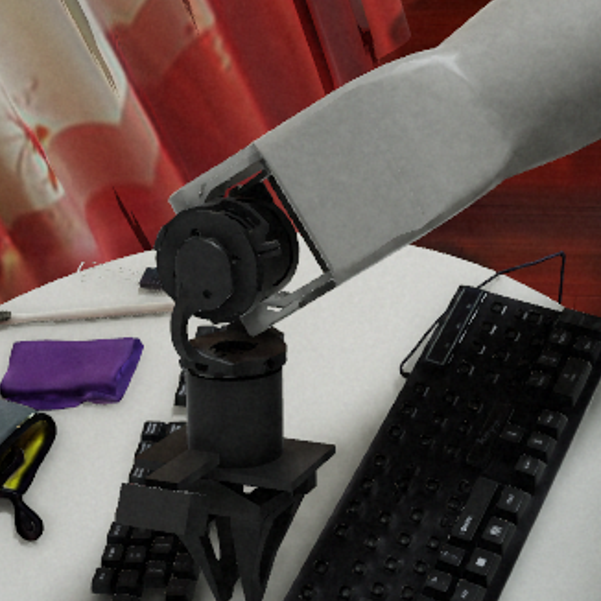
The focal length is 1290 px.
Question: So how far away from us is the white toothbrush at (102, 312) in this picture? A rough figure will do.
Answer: ~105 centimeters

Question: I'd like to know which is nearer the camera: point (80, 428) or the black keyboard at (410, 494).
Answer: The black keyboard at (410, 494)

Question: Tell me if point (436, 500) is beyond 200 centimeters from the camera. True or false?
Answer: False

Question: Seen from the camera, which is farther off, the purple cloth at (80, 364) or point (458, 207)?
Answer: The purple cloth at (80, 364)

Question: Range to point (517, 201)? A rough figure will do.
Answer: ~206 centimeters

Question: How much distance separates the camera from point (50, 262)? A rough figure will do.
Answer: ~146 centimeters

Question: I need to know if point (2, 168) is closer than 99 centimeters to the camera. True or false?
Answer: False

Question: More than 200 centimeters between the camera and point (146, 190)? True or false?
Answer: False

